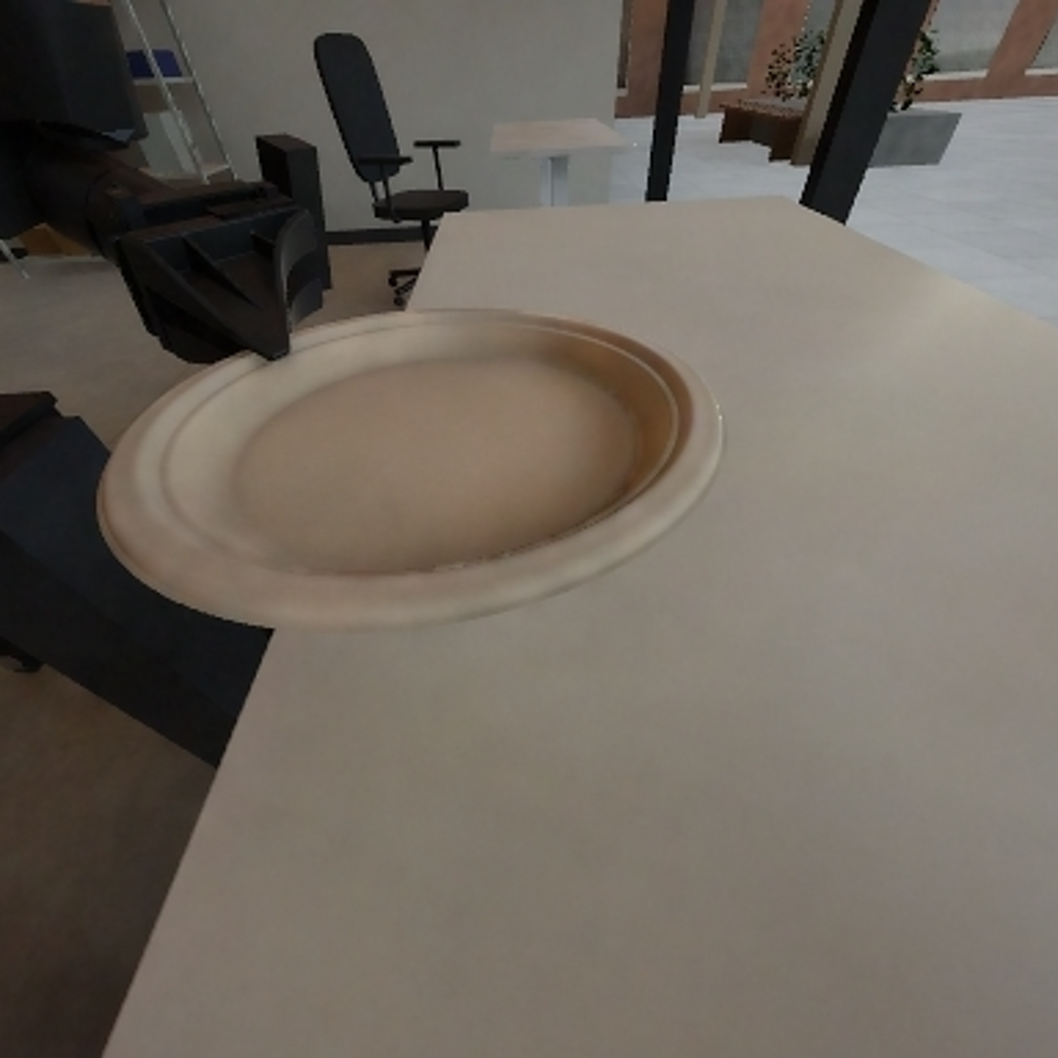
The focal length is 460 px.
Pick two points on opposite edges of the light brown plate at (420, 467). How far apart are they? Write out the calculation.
True size: about 19.6 cm
Opposite edges: (96, 508), (727, 430)
Apparent size = sqrt((727 - 96)^2 + (508 - 430)^2) = 636 px
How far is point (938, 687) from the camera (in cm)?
24.5
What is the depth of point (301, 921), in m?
0.187
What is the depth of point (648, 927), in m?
0.182
